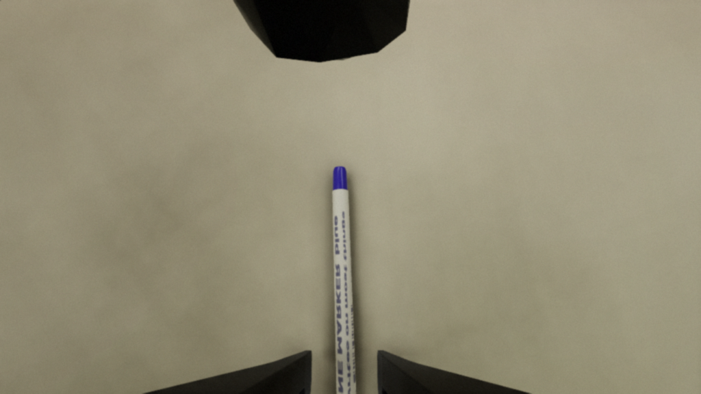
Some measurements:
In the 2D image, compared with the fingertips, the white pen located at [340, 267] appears higher.
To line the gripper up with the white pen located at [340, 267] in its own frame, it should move 2 mm to the left and 39 mm up.
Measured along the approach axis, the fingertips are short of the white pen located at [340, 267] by 9 mm.
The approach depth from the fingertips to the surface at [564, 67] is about 38 mm.
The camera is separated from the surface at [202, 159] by 137 mm.
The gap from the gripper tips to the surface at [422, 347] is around 37 mm.
